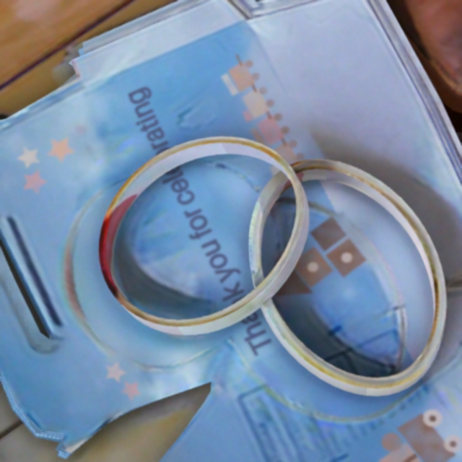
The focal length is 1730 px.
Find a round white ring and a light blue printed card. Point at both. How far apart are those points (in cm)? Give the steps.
Round white ring: pixel (106, 245), depth ≈ 70.0 cm
Light blue printed card: pixel (32, 328), depth ≈ 69.9 cm
Gap across the image ≈ 4.5 cm
Depth gap = 70.0 − 69.9 = 0.1 cm
Total distance = √(gap across the image² + depth gap²) = √(4.5² + 0.1²) = 4.5 cm
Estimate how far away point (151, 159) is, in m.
0.707
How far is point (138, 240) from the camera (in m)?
0.712
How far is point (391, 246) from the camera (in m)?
0.704
